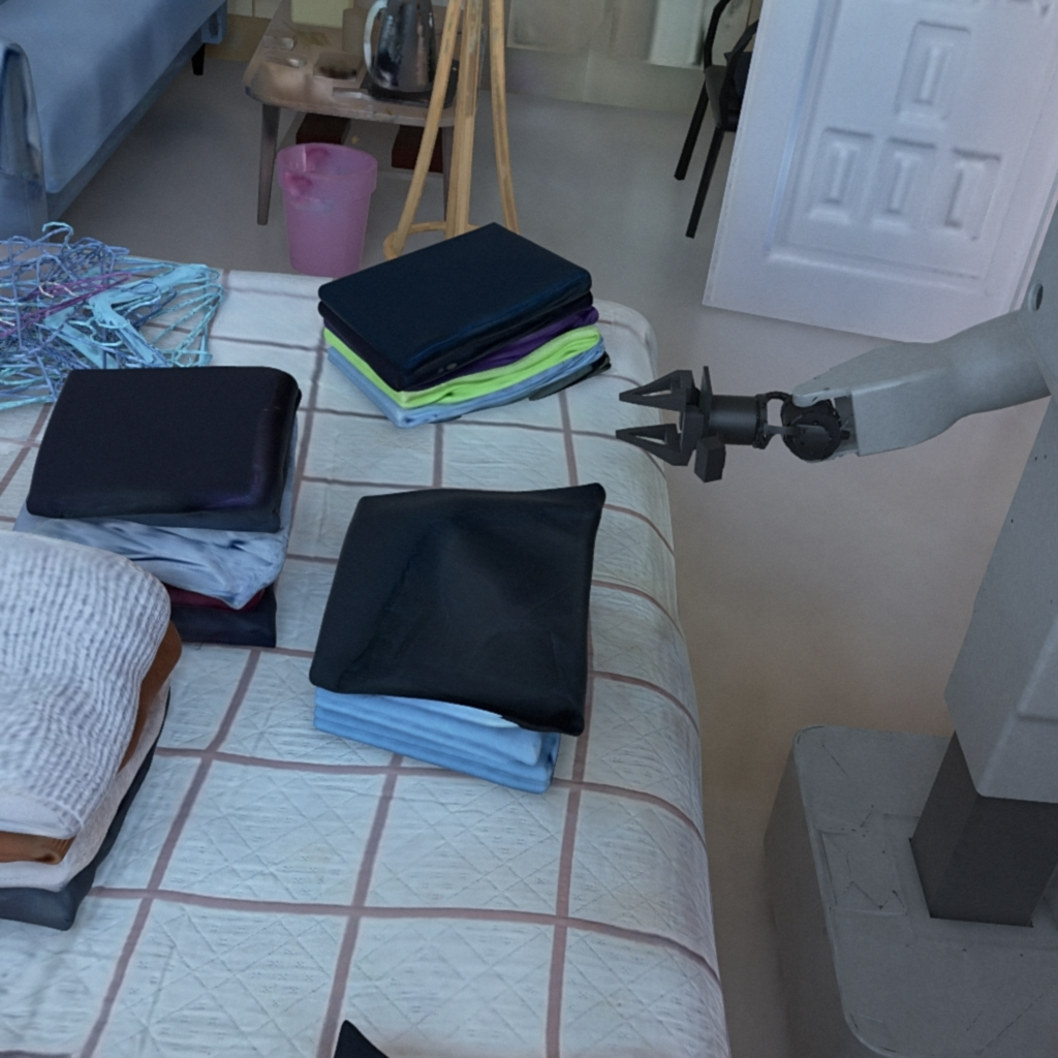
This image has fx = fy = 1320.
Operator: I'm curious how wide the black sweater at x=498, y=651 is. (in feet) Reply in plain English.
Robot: Close to 0.8 ft.
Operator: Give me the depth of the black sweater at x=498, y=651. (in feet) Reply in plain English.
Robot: Roughly 4.1 ft.
